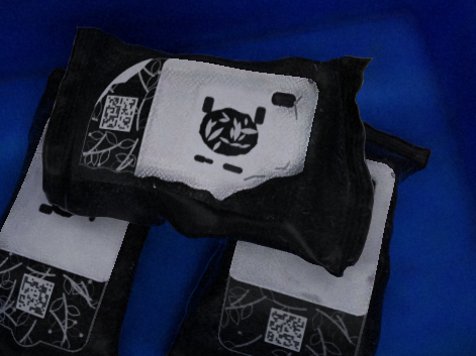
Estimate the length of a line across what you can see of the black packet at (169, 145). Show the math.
Real size ≈ 13.2 cm
Opposite edges: (45, 131), (368, 168)
Apparent size = sqrt((368 - 45)^2 + (168 - 131)^2) = 325 px
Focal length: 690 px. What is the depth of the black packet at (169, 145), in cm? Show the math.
Depth = focal length * real size / apparent size = 690 * 13.2 / 325 = 28.0 cm
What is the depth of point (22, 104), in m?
0.342
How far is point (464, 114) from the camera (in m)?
0.324
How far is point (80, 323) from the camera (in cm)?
27.5
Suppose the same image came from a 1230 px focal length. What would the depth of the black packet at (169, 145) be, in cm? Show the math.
Depth = focal length * real size / apparent size = 1230 * 13.2 / 325 = 50.0 cm
